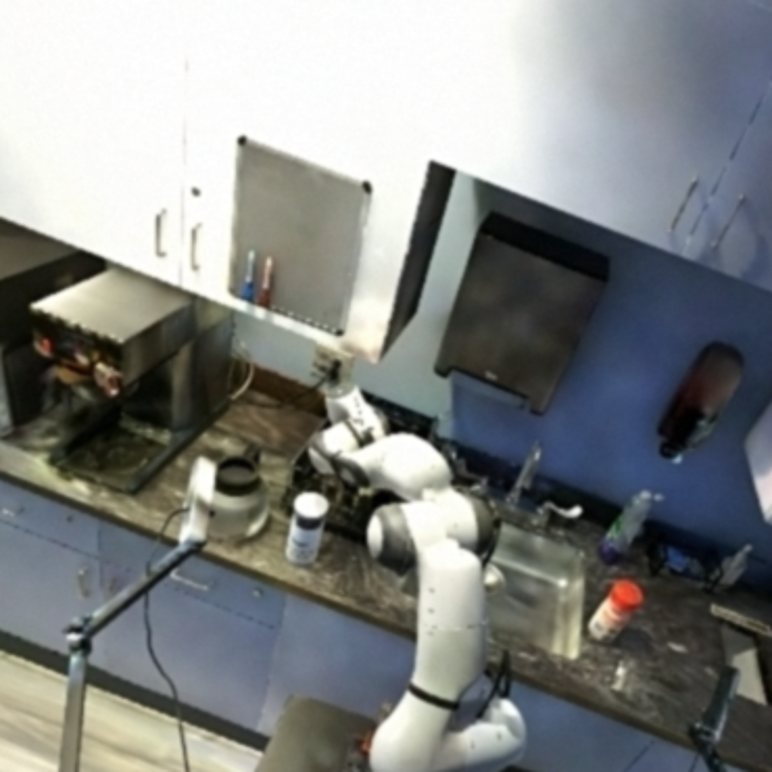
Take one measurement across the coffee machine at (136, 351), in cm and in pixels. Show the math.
Real size ≈ 51.8 cm
Endpoints: (125, 265), (154, 477)
Size in the image = √((154 - 125)² + (477 - 265)²) = 214 px
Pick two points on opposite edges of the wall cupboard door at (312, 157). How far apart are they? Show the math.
Real size ≈ 49.9 cm
Endpoints: (185, 129), (425, 183)
Size in the image = √((425 - 185)² + (183 - 129)²) = 246 px
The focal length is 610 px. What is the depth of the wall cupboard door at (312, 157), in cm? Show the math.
Depth = focal length × real size / size in the image = 610 × 49.9 / 246 = 123.7 cm
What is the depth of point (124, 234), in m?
1.37
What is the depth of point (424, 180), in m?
1.17
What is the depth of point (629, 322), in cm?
156.0
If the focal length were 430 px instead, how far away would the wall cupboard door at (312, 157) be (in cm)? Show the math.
Depth = focal length × real size / size in the image = 430 × 49.9 / 246 = 87.2 cm
